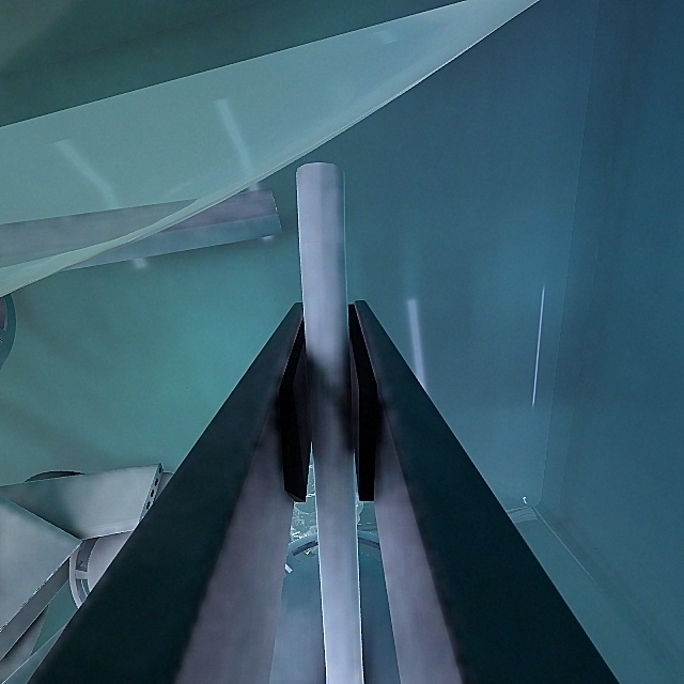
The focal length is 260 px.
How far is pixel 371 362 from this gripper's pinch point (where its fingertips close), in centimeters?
4.6

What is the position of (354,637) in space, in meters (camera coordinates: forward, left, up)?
(0.074, -0.004, -0.084)

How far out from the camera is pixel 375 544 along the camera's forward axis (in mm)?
144

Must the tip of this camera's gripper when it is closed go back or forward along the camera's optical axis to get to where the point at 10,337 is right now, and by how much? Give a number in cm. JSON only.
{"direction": "forward", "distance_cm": 5.3}

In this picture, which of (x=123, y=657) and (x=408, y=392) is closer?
(x=123, y=657)

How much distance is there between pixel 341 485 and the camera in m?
0.063

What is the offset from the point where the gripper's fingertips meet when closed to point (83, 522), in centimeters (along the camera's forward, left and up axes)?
(7.6, 16.6, -11.9)

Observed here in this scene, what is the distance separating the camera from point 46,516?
0.171 m

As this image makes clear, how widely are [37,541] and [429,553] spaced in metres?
0.249

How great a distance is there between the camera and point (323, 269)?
2.05 inches

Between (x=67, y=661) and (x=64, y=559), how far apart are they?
0.760 feet

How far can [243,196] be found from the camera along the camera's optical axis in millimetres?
99

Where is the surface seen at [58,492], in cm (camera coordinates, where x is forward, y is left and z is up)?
(18.2, 20.0, -10.6)

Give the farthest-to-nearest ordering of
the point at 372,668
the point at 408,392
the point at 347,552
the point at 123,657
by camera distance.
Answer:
1. the point at 372,668
2. the point at 347,552
3. the point at 408,392
4. the point at 123,657

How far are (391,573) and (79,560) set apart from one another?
0.283 m

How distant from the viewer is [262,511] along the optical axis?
32 millimetres

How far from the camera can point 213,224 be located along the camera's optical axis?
103 mm

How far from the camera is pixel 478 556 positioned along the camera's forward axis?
0.76 inches

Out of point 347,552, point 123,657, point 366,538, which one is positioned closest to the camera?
point 123,657

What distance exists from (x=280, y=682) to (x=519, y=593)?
0.126m

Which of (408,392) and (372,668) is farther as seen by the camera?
(372,668)

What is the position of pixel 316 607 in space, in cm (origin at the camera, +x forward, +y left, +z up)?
(10.6, 1.0, -10.9)

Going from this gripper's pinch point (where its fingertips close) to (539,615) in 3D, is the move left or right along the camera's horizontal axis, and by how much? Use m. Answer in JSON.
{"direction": "right", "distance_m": 0.016}

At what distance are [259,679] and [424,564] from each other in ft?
0.087

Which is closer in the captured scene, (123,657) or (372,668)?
(123,657)

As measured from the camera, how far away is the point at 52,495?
0.181 metres
